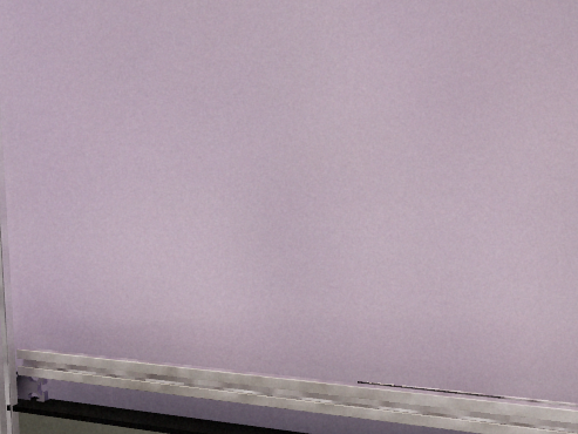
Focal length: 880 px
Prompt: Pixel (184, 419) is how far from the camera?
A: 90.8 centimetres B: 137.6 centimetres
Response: A: 90.8 centimetres

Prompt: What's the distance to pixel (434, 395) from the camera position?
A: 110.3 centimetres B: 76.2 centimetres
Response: B: 76.2 centimetres

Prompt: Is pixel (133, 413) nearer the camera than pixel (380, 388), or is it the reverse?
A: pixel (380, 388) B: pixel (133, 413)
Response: A: pixel (380, 388)

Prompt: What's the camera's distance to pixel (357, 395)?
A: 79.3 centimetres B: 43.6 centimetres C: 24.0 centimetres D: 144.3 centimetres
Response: A: 79.3 centimetres

